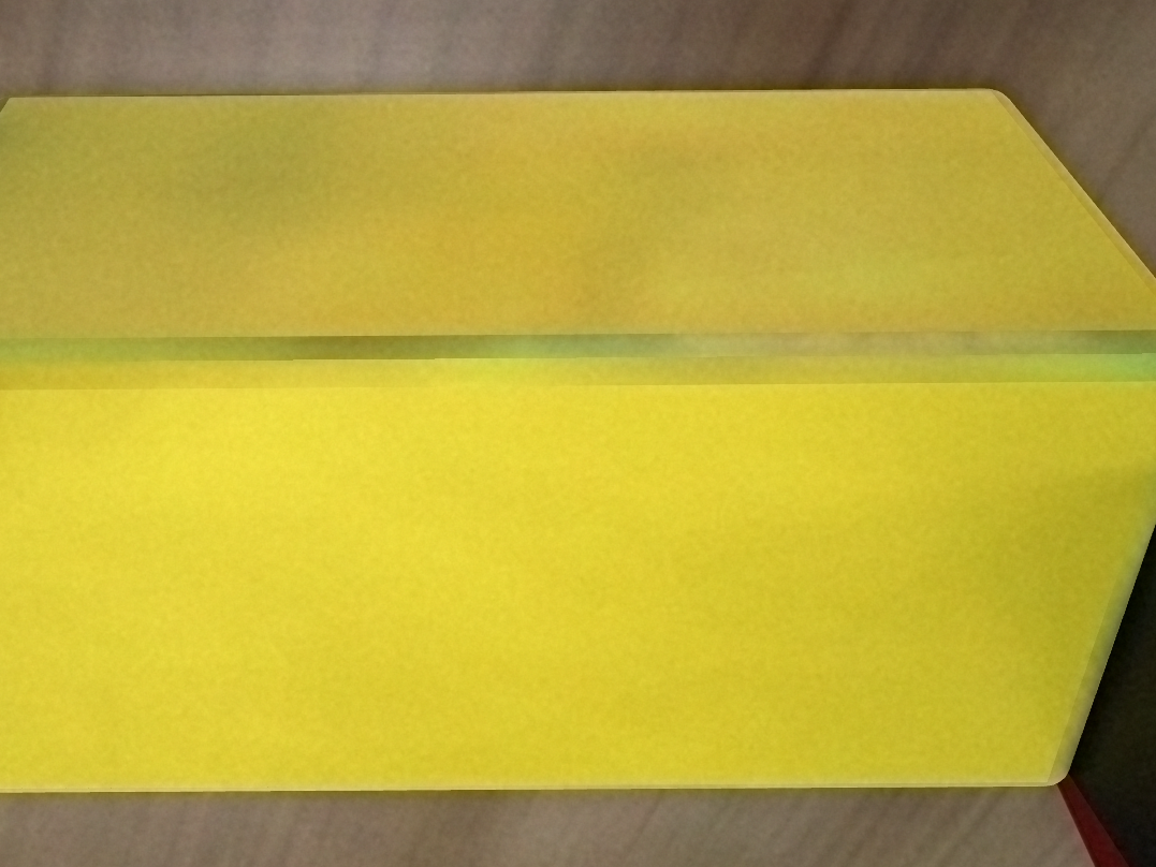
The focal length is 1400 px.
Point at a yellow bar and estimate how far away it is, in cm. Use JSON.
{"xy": [257, 540], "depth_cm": 6.6}
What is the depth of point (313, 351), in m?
0.06
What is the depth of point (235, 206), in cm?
7.1
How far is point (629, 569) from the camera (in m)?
0.07
